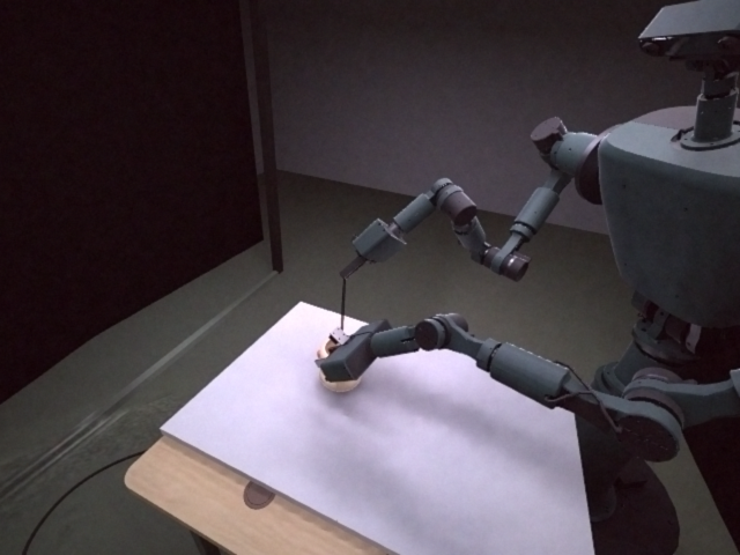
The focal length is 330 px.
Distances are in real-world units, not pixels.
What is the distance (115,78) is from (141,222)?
0.686m

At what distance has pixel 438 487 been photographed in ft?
2.028

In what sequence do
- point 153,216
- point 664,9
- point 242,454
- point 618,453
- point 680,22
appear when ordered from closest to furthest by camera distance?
point 680,22 < point 664,9 < point 242,454 < point 618,453 < point 153,216

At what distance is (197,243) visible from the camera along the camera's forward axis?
2222 mm

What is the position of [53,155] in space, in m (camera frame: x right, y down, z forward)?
(-1.334, -0.515, 1.407)

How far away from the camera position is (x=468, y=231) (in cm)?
76.9

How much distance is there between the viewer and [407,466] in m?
0.647

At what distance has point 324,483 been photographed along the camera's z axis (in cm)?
60.8

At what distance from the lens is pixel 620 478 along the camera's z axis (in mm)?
1008

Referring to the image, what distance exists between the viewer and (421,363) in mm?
882

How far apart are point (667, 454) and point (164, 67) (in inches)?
91.61

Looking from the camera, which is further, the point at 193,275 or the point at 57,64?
the point at 193,275

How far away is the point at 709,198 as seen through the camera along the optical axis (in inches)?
17.65

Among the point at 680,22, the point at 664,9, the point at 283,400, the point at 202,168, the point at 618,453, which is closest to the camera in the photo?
the point at 680,22

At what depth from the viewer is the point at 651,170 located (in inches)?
20.30

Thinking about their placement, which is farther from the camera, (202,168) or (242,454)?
(202,168)

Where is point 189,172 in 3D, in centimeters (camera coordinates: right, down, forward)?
(-109.4, -63.3, 201.7)

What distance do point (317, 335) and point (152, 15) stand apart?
1814 mm

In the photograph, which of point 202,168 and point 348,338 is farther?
point 202,168

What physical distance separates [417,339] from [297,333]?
1.587 feet

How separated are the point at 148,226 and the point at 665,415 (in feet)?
7.245

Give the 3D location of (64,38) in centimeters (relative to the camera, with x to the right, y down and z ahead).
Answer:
(-123.3, -96.3, 134.5)

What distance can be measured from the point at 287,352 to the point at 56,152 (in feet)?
4.677
